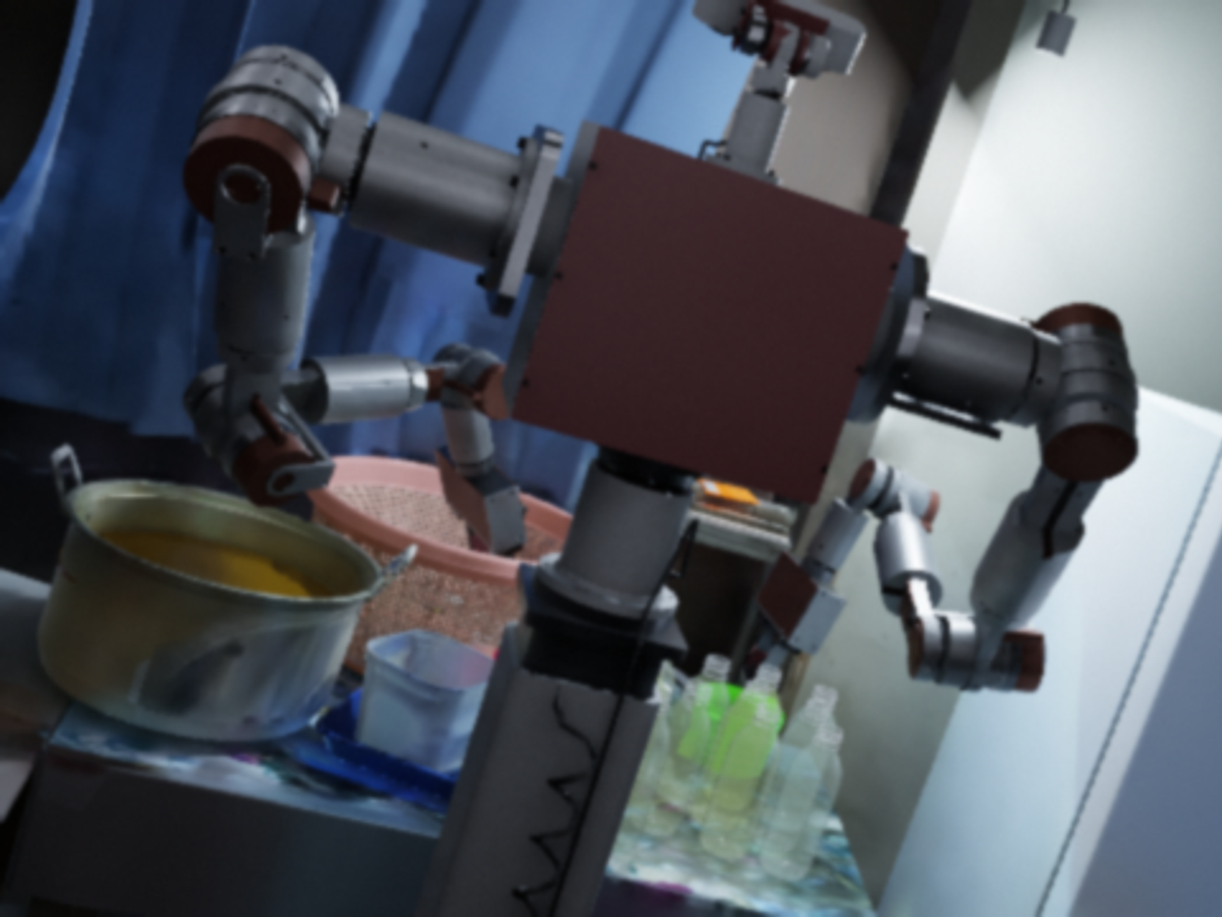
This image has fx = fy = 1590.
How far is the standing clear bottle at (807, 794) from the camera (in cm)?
179.0
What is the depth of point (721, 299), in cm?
136.4
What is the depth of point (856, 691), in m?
2.42
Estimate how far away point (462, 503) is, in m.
2.00
